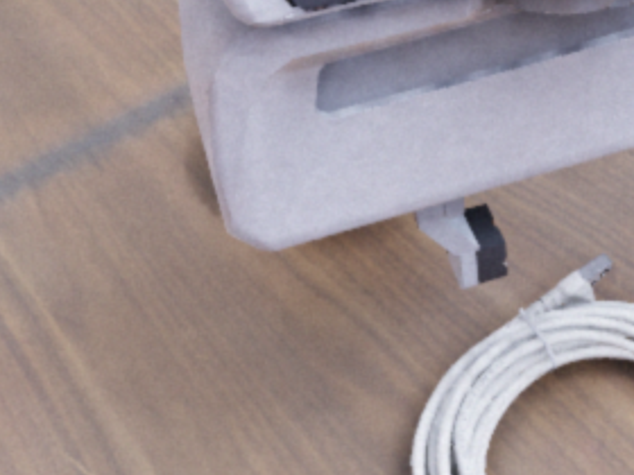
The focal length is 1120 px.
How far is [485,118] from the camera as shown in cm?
28.0

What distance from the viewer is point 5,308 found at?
55.6cm

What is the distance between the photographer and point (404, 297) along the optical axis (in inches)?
20.27

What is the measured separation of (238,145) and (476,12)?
6.2 centimetres

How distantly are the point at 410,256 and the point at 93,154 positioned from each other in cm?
19.6

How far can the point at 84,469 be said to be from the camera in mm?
480

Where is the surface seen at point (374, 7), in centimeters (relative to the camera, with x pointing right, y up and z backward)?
(1.2, 4.8, -24.0)

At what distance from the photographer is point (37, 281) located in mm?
566

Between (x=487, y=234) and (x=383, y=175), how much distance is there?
0.058 meters

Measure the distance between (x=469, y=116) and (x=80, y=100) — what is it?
0.424 meters

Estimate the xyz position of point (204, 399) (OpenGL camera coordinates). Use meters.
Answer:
(-0.049, -0.071, -0.494)

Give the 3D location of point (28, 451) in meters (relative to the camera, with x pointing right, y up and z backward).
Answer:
(-0.123, -0.092, -0.492)

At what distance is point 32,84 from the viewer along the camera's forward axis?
0.682 meters

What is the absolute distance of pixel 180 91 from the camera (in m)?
0.654

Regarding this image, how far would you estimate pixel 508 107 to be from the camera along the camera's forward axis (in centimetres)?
27.9

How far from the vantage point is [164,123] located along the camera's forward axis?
2.087 feet
